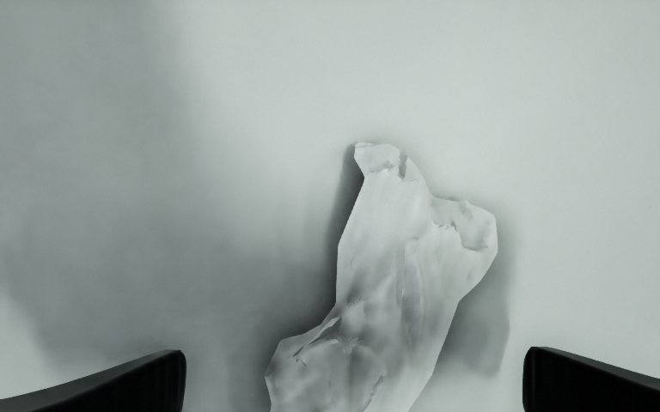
| the white crumpled tissue at pixel 395,351 depth (from camera) | 0.091 meters |
| depth reading for the point at 213,378 | 0.115 meters |
| the point at 455,37 z-depth | 0.090 meters |
| real distance the point at 104,324 to the white crumpled tissue at pixel 395,351 | 0.095 meters |
| depth to the point at 55,234 | 0.103 meters |
| sensor-to-point at 583,320 distance | 0.110 meters |
